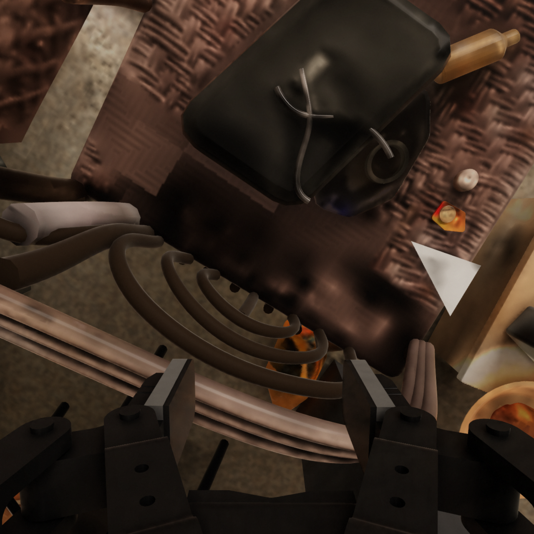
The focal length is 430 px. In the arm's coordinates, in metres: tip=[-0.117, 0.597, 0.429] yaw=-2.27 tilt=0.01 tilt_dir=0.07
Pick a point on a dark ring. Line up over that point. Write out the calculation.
Dark ring: at (402, 148)
Spot straight below the gripper: (270, 255)
Gap right in the picture ~ 0.142 m
Gap up in the picture ~ 0.122 m
Picture right, in the arm's axes = (cos(yaw), sin(yaw)) = (cos(-2.27), sin(-2.27)) = (-0.644, -0.765)
Picture up, in the arm's axes = (-sin(yaw), cos(yaw)) = (0.765, -0.644)
Move = gap right * picture right + gap up * picture up = 0.142 * (-0.644, -0.765) + 0.122 * (0.765, -0.644) = (0.002, -0.187) m
New position = tip + move = (-0.117, 0.597) + (0.002, -0.187) = (-0.115, 0.410) m
Distance to move = sqrt(0.002**2 + (-0.187)**2) = 0.187 m
Already lined up (within 0.02 m)? 0.187 >= 0.02, so no
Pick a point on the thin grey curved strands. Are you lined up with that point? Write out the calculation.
Thin grey curved strands: at (278, 92)
Spot straight below the gripper: (270, 255)
Gap right in the picture ~ 0.007 m
Gap up in the picture ~ 0.169 m
Picture right, in the arm's axes = (cos(yaw), sin(yaw)) = (cos(-2.27), sin(-2.27)) = (-0.644, -0.765)
Picture up, in the arm's axes = (-sin(yaw), cos(yaw)) = (0.765, -0.644)
Move = gap right * picture right + gap up * picture up = 0.007 * (-0.644, -0.765) + 0.169 * (0.765, -0.644) = (0.125, -0.114) m
New position = tip + move = (-0.117, 0.597) + (0.125, -0.114) = (0.008, 0.483) m
Distance to move = sqrt(0.125**2 + (-0.114)**2) = 0.169 m
Lined up (within 0.02 m)? 0.169 >= 0.02, so no
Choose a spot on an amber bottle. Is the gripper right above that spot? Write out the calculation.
Amber bottle: at (458, 63)
Spot straight below the gripper: (270, 255)
Gap right in the picture ~ 0.197 m
Gap up in the picture ~ 0.209 m
Picture right, in the arm's axes = (cos(yaw), sin(yaw)) = (cos(-2.27), sin(-2.27)) = (-0.644, -0.765)
Picture up, in the arm's axes = (-sin(yaw), cos(yaw)) = (0.765, -0.644)
Move = gap right * picture right + gap up * picture up = 0.197 * (-0.644, -0.765) + 0.209 * (0.765, -0.644) = (0.033, -0.285) m
New position = tip + move = (-0.117, 0.597) + (0.033, -0.285) = (-0.084, 0.312) m
Distance to move = sqrt(0.033**2 + (-0.285)**2) = 0.287 m
Lined up (within 0.02 m)? 0.287 >= 0.02, so no
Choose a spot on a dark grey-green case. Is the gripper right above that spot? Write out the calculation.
Dark grey-green case: at (396, 54)
Spot straight below the gripper: (270, 255)
Gap right in the picture ~ 0.119 m
Gap up in the picture ~ 0.203 m
Picture right, in the arm's axes = (cos(yaw), sin(yaw)) = (cos(-2.27), sin(-2.27)) = (-0.644, -0.765)
Picture up, in the arm's axes = (-sin(yaw), cos(yaw)) = (0.765, -0.644)
Move = gap right * picture right + gap up * picture up = 0.119 * (-0.644, -0.765) + 0.203 * (0.765, -0.644) = (0.079, -0.222) m
New position = tip + move = (-0.117, 0.597) + (0.079, -0.222) = (-0.038, 0.375) m
Distance to move = sqrt(0.079**2 + (-0.222)**2) = 0.236 m
Lined up (within 0.02 m)? 0.236 >= 0.02, so no
